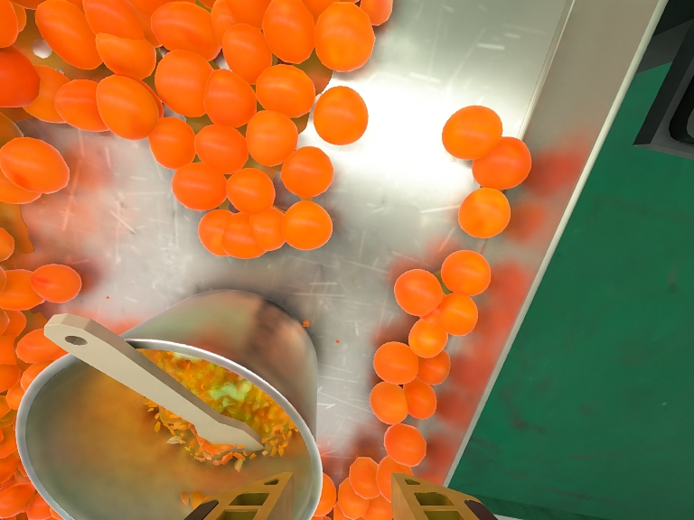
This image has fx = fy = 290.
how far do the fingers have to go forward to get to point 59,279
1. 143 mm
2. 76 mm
2
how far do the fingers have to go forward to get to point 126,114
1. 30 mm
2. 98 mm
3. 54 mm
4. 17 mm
1
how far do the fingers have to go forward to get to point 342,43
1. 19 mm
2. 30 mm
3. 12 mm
2
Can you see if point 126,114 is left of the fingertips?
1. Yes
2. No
1
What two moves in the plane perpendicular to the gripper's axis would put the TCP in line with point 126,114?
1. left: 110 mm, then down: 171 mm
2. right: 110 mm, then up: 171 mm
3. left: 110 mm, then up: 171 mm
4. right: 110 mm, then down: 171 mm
3
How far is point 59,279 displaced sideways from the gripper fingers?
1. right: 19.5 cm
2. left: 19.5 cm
2
